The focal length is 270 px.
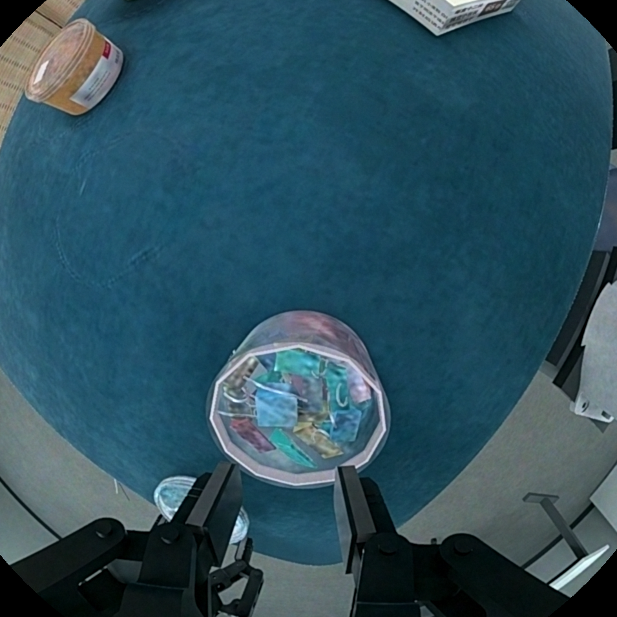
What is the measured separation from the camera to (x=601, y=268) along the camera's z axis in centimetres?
16.6

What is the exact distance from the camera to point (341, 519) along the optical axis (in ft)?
0.231

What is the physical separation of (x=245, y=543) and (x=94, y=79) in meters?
0.462

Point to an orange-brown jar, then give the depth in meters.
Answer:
(91,90), 0.128 meters

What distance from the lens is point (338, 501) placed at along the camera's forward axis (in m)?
0.078

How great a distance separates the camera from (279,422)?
0.145 m

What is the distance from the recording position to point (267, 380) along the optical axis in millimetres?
167

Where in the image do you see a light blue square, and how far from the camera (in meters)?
(283, 406), 0.142 meters

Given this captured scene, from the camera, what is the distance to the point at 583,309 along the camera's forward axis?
7.05 inches

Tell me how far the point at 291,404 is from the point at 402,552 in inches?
4.04

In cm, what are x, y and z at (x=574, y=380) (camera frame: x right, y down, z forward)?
(26.8, 7.5, 17.7)

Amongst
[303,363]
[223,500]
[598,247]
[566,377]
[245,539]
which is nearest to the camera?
[223,500]

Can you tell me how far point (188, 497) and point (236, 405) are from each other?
90 mm

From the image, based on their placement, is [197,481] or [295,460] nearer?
[197,481]

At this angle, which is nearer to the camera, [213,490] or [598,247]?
[213,490]

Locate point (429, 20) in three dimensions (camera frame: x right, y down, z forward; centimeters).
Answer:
(10.0, -23.3, 11.7)

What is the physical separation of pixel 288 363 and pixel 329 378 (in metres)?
0.024

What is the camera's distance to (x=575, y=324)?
184mm

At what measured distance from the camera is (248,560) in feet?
0.613
